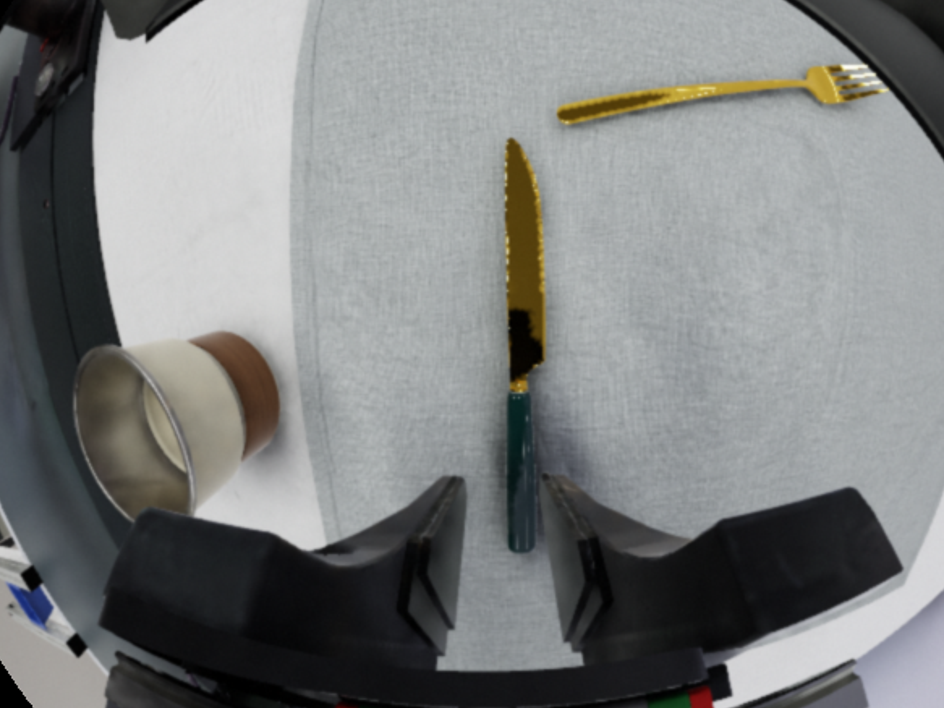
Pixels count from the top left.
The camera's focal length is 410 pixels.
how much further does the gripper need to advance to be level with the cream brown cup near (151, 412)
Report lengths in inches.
0.8 inches
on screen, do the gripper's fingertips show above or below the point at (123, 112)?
below
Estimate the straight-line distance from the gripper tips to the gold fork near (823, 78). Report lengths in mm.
266 millimeters
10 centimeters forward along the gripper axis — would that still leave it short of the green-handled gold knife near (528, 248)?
no
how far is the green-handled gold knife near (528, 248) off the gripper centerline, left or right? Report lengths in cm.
right by 1.3 centimeters
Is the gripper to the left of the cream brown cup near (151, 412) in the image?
no
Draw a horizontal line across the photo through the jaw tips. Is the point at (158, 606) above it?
no
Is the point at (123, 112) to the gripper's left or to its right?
left
